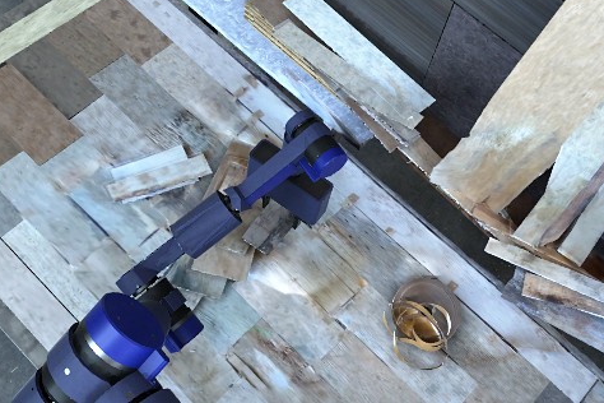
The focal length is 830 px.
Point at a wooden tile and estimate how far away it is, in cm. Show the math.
Pixel: (182, 272)
Edges: (177, 268), (224, 288)
Span in pixels = √((224 - 177)² + (288 - 268)²) = 51 px
Actual span ≈ 9.2 cm
Distance from the camera = focal length · actual span / span in pixels = 830 · 9.2 / 51 = 149.7 cm
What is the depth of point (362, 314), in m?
1.506
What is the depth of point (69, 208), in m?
1.532
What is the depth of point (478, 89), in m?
1.529
